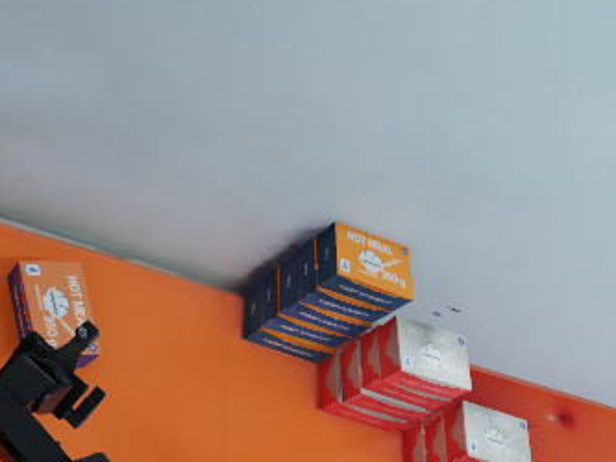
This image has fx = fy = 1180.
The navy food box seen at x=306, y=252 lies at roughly two hundred fourteen centimetres from the camera.
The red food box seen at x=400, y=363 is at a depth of two hundred twelve centimetres.
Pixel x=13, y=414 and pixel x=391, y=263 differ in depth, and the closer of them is pixel x=13, y=414.
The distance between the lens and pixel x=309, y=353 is two hundred twenty-eight centimetres.
